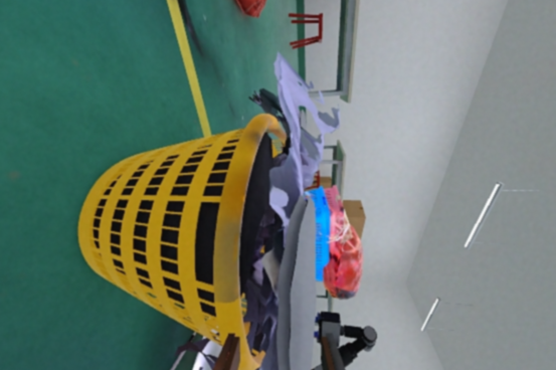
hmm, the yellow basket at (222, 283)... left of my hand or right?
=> Left.
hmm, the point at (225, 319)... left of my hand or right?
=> Left.
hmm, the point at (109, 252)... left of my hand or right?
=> Left.
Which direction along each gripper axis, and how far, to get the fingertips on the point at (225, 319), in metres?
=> 0.054 metres left, 0.038 metres down, 0.069 metres forward.
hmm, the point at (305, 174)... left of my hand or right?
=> Right.
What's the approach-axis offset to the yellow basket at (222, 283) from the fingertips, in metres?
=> About 0.068 metres.
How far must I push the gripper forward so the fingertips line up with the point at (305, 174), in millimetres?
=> About 260 millimetres.
